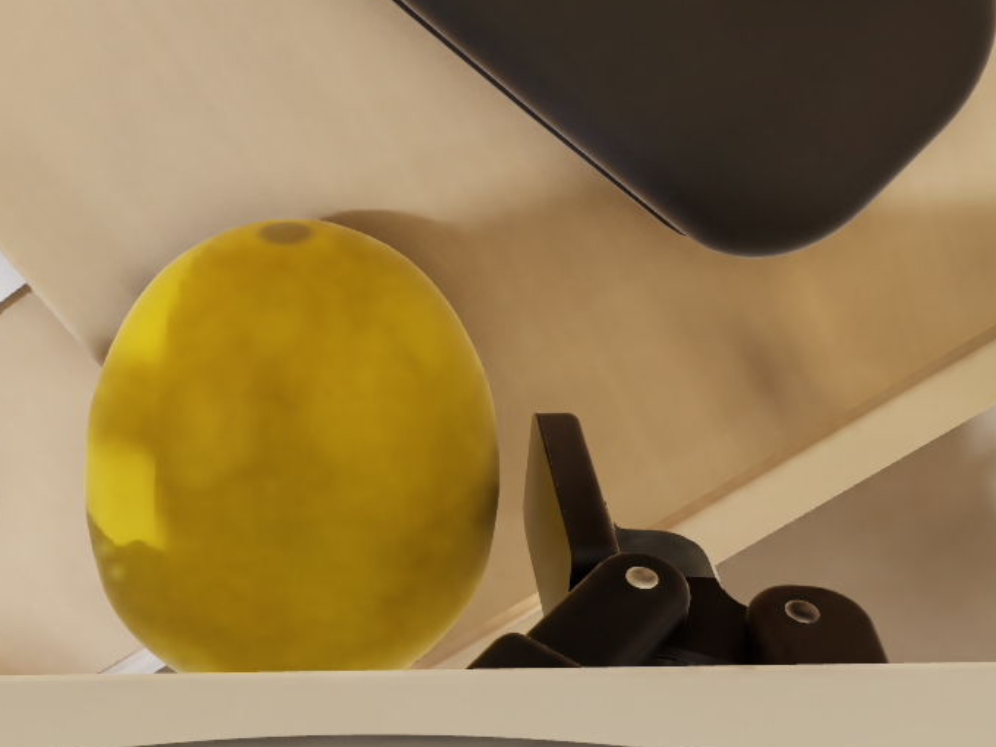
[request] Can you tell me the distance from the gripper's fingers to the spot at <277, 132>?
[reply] Approx. 4.7 cm
